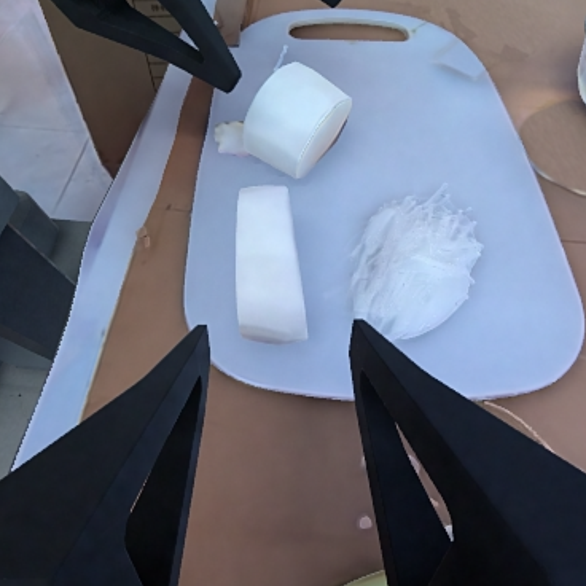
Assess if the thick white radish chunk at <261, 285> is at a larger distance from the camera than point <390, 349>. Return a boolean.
True
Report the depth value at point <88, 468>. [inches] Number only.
2.2
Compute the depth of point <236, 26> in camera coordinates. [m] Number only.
0.284
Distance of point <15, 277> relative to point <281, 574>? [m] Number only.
0.472
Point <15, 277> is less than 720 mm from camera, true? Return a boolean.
True
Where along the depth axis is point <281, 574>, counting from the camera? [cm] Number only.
15.7
